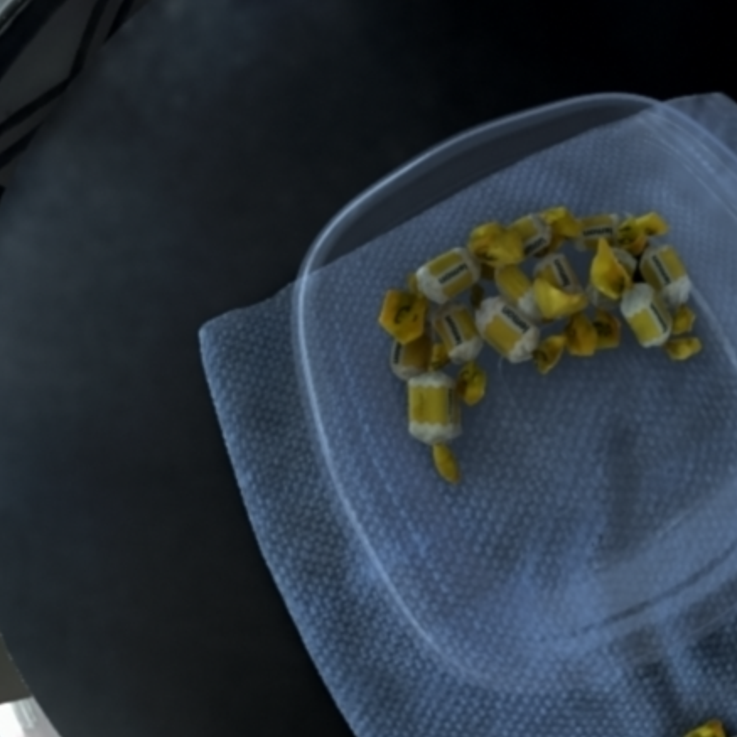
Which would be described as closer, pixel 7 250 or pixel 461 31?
pixel 461 31

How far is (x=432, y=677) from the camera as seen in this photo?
6.03 inches

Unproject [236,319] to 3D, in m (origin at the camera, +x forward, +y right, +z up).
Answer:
(0.205, -0.062, 0.022)

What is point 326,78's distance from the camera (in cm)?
25.5

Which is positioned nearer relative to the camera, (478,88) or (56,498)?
(478,88)

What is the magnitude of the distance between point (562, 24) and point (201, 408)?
320 mm

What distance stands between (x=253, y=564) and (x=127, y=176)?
0.289 metres

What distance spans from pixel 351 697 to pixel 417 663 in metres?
0.033

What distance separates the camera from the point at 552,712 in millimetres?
134

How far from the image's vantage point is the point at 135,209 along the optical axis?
10.97 inches

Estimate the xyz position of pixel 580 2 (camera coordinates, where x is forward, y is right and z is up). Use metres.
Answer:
(0.213, 0.143, 0.251)

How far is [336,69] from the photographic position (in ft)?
0.834

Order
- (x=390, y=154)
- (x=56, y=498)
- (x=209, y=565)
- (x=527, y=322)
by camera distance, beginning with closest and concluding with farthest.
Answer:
(x=527, y=322) < (x=209, y=565) < (x=390, y=154) < (x=56, y=498)

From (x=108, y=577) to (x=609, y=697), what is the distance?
25.9 cm

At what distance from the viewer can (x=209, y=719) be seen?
0.593 ft

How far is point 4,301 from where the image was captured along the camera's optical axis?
0.320 m

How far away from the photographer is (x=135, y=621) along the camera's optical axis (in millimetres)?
206

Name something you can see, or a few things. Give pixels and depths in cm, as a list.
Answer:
- sweet [498, 319]: 16.2 cm
- chair [9, 43]: 37.2 cm
